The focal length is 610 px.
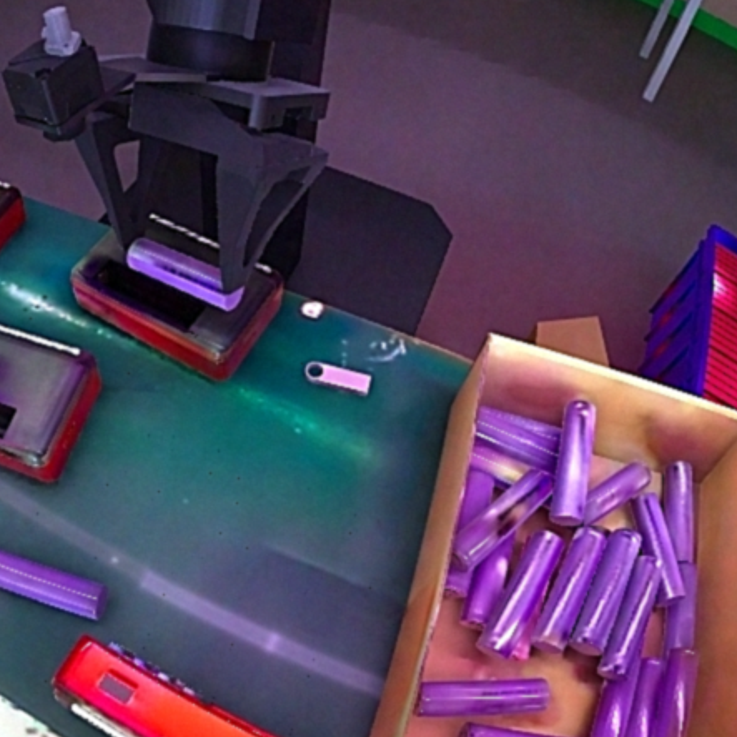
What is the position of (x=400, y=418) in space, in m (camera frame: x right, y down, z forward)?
(0.018, 0.029, 0.350)

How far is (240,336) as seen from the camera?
32.4cm

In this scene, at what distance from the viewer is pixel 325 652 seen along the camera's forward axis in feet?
0.90

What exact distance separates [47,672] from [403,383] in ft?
0.83

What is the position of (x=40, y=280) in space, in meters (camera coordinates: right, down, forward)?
(-0.212, -0.057, 0.353)

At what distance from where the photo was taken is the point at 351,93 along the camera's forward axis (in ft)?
5.76

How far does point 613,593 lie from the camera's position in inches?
10.90

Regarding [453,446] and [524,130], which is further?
[524,130]

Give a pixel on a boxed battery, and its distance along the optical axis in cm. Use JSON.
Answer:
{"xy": [647, 506], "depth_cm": 32.4}

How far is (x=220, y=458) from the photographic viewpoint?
31.7 centimetres

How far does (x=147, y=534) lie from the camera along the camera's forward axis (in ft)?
0.94

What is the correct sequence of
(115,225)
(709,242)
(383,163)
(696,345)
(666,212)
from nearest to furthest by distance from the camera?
(115,225) → (696,345) → (709,242) → (383,163) → (666,212)

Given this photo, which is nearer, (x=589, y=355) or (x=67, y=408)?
(x=67, y=408)

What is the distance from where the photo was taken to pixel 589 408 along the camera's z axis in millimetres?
317

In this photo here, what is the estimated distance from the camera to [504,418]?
1.107ft

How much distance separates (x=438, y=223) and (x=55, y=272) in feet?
2.91

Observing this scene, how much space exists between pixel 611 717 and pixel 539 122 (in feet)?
6.34

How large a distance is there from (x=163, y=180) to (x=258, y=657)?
1.02 metres
